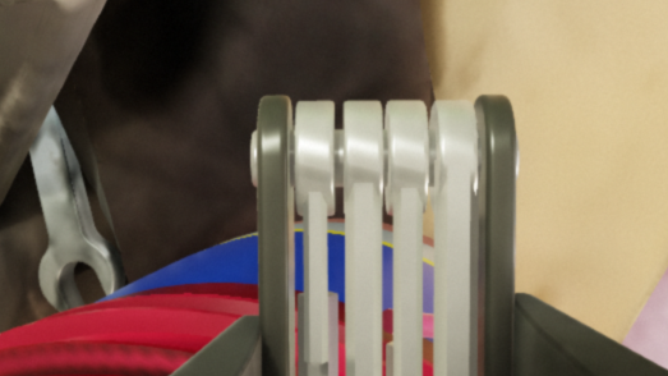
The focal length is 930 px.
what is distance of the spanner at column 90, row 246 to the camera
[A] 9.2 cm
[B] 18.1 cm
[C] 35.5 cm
[C]
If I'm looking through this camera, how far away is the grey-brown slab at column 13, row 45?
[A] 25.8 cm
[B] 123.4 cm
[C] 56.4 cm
[A]
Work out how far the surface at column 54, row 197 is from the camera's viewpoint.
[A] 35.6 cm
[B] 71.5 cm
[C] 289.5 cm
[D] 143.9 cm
[A]
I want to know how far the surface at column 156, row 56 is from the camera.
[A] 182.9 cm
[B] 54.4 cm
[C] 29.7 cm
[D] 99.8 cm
[C]
